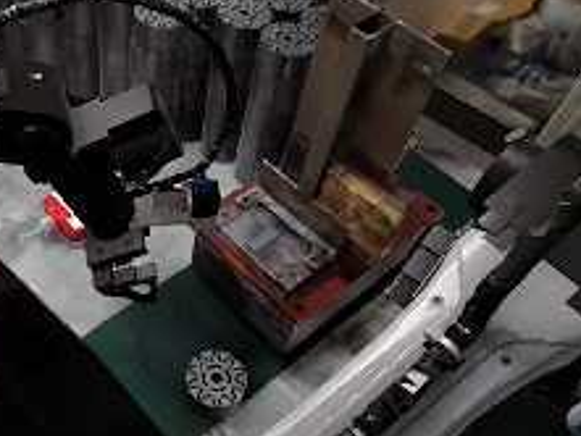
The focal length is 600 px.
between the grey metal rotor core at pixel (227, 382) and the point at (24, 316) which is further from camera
Looks like the point at (24, 316).

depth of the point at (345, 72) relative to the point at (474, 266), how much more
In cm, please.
Something like 34.7 cm.

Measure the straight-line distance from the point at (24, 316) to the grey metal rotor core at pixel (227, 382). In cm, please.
81.0 cm or so.

